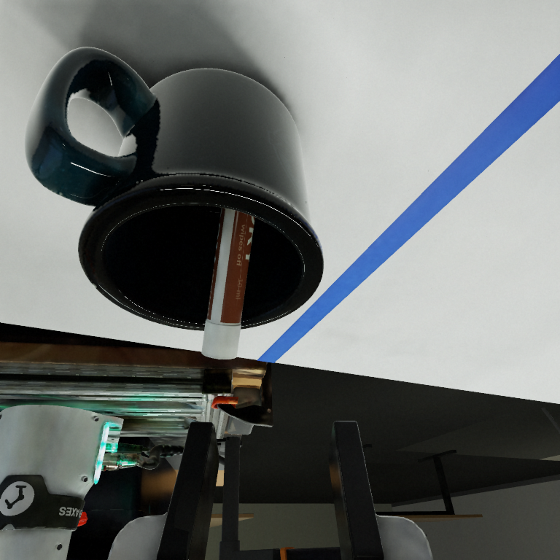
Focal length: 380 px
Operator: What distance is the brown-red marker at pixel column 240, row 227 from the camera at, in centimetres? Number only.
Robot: 18.3
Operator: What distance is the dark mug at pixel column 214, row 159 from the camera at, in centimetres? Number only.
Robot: 14.0
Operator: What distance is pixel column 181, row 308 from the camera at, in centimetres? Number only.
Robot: 20.2
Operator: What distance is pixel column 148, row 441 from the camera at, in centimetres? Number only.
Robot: 83.7
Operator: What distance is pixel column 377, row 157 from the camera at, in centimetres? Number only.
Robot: 23.1
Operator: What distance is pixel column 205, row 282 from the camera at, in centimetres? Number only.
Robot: 21.6
